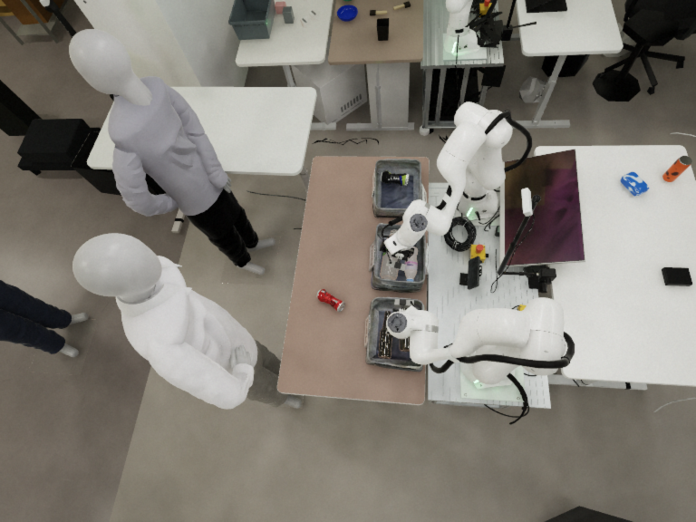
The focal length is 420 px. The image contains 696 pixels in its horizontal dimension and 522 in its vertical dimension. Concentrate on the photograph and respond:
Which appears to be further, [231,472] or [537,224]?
[231,472]

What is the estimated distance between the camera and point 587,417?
7.681ft

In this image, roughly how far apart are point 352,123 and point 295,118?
1095mm

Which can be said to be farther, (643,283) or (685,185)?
(685,185)

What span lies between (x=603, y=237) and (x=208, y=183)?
75.70 inches

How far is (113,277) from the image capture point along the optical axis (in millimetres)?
1050

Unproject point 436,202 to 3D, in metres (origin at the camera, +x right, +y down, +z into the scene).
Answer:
(0.463, -0.306, 2.195)

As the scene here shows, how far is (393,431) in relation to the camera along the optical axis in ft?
7.94

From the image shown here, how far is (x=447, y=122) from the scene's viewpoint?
3152 millimetres

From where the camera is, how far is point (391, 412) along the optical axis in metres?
2.46

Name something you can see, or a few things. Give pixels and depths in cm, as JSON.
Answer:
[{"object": "black box", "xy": [681, 279], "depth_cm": 182.0}, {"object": "orange tin", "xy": [669, 177], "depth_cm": 201.6}, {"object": "blue white packet", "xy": [637, 187], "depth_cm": 199.4}]

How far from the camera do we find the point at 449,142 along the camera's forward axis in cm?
149.9

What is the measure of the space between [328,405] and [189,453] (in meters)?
0.87

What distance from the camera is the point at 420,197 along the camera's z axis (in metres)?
2.03

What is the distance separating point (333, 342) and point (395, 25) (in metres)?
2.14

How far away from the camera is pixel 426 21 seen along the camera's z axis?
2.78 m

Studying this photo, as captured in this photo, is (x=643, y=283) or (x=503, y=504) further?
(x=503, y=504)

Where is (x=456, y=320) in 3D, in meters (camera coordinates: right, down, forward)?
(0.497, 0.273, 1.924)
